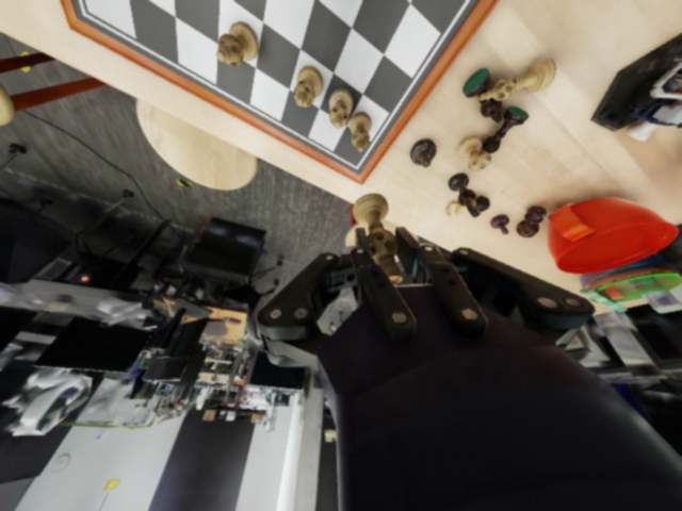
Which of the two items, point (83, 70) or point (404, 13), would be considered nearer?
point (404, 13)

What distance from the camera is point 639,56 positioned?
0.22 meters

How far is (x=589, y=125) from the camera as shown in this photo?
0.28m

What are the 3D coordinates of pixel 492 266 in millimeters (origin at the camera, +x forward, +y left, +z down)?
(106, -77, 6)

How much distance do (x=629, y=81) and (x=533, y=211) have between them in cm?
18.2

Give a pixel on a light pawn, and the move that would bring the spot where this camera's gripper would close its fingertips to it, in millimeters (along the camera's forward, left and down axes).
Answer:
[547,72], offset (50, -185, -177)

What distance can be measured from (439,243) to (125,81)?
1.911 feet

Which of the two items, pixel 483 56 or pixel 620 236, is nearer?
pixel 483 56

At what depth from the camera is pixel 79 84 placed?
0.78 m

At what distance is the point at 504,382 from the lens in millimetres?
37

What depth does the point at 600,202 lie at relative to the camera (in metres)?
0.35

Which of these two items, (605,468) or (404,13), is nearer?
(605,468)

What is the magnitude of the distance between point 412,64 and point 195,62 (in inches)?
9.55

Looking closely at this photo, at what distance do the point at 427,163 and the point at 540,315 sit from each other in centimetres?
26.5

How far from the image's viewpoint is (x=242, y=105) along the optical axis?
26.8 cm

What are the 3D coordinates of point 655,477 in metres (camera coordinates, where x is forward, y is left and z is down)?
(0.027, -0.041, 0.029)

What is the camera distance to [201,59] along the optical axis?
0.23m

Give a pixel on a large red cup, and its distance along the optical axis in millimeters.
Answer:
(624, 234), 380 millimeters

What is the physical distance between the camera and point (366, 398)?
0.04 metres
